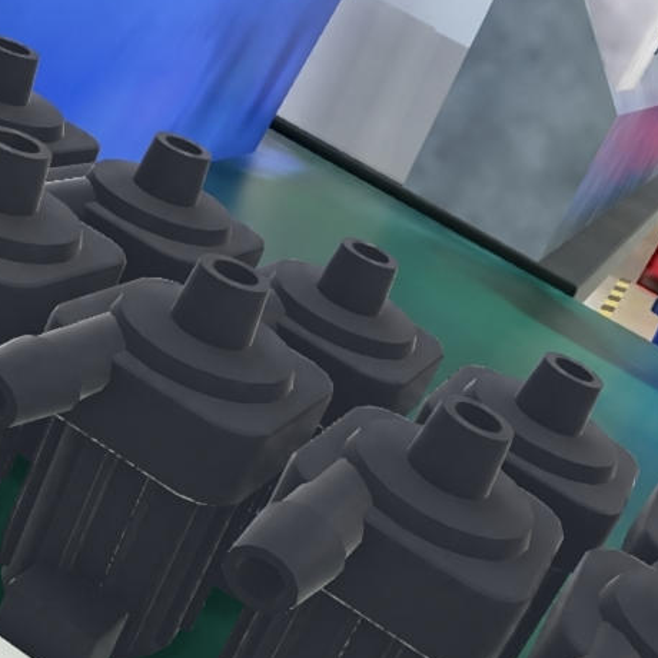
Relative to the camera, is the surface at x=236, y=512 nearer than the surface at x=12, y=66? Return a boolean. true
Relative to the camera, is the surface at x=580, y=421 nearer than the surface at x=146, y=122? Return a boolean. true
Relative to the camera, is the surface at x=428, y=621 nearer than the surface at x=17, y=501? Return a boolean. true
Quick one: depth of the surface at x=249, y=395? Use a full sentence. Seen from the camera, the surface at x=249, y=395 lies at a depth of 7.1 in.
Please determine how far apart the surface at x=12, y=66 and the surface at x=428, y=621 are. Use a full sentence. The actual distance between the surface at x=12, y=66 and the surface at x=428, y=621 is close to 5.7 in.
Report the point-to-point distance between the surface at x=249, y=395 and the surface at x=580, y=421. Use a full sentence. The surface at x=249, y=395 and the surface at x=580, y=421 sit about 2.6 in from each other.
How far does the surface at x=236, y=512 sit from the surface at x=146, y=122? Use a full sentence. Taking depth into account, the surface at x=146, y=122 and the surface at x=236, y=512 are 9.2 in apart.
